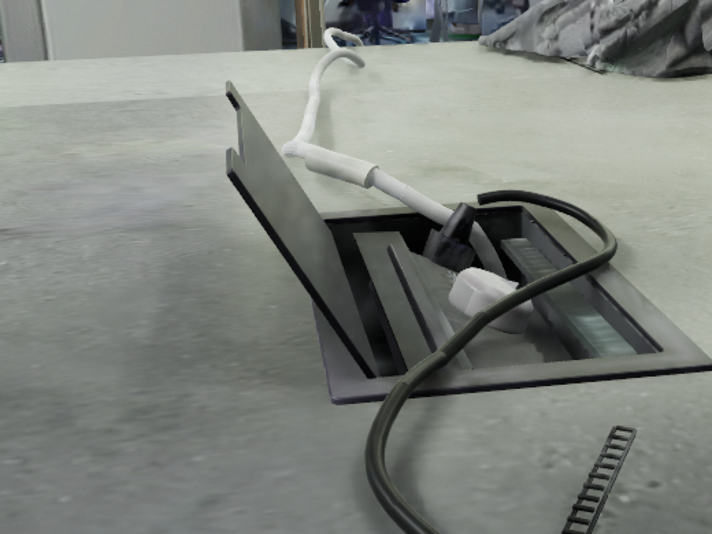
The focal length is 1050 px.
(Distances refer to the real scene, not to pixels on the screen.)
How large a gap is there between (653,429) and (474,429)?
0.185 ft

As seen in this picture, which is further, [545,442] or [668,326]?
[668,326]

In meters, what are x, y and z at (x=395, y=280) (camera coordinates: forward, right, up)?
(0.487, 0.018, -0.006)

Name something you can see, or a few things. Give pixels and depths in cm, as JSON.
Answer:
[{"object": "white cable", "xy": [429, 207], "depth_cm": 55.1}, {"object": "grey cloth", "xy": [663, 23], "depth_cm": 97.2}]

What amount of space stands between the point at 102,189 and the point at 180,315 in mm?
237

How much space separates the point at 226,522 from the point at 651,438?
13.2cm

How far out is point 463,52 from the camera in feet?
4.059

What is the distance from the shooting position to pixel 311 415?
13.83 inches

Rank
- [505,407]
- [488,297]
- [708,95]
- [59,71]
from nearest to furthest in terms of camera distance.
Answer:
[505,407]
[488,297]
[708,95]
[59,71]

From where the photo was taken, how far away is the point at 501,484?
305 millimetres

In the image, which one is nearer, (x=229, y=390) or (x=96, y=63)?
(x=229, y=390)

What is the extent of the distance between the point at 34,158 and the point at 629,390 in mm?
520

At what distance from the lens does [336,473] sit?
315mm

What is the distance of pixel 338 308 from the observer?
1.269ft

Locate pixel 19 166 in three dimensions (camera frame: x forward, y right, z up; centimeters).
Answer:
(72.6, -23.0, 6.9)

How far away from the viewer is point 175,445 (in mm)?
336

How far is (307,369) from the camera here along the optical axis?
387mm

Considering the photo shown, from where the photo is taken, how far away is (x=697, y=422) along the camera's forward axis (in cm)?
33.4
